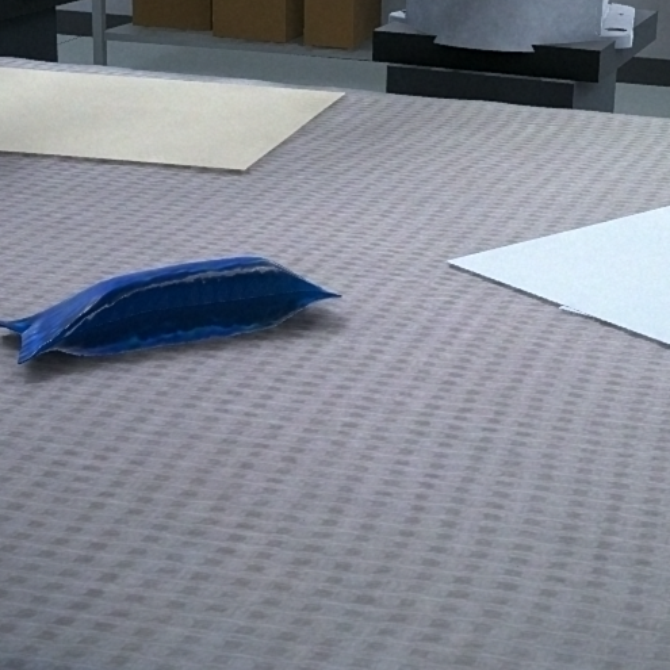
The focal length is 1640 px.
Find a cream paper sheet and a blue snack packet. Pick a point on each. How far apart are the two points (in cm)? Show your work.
Cream paper sheet: pixel (161, 108), depth ~ 101.6 cm
Blue snack packet: pixel (177, 318), depth ~ 62.3 cm
Difference across the image ~ 13.6 cm
Depth difference = 101.6 - 62.3 = 39.3 cm
Distance = sqrt(difference across the image**2 + depth difference**2) = sqrt(13.6**2 + 39.3**2) = 41.6 cm
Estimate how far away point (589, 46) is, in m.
1.17
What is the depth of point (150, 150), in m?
0.91
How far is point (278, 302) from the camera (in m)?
0.64
